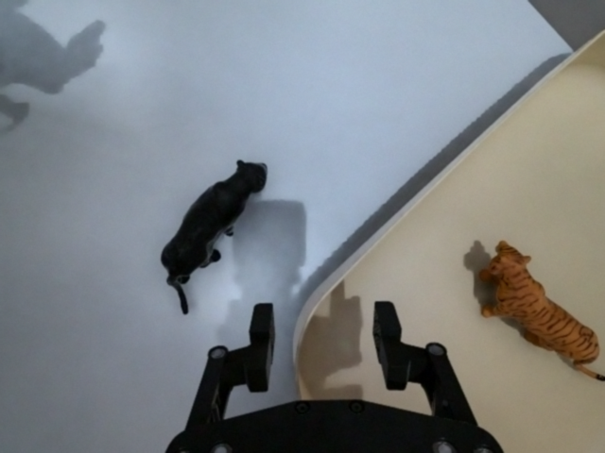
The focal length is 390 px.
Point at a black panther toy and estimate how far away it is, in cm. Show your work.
Location: (200, 226)
Opposite edges: (172, 286), (247, 162)
Size in the image = sqrt((247 - 172)**2 + (286 - 162)**2) = 145 px
Real size ~ 8.8 cm
Depth = focal length * real size / size in the image = 390 * 8.8 / 145 = 23.7 cm
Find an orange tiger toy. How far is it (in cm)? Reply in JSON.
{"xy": [526, 297], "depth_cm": 23.8}
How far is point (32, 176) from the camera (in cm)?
26.5
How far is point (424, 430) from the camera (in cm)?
10.9
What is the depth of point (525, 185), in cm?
30.3
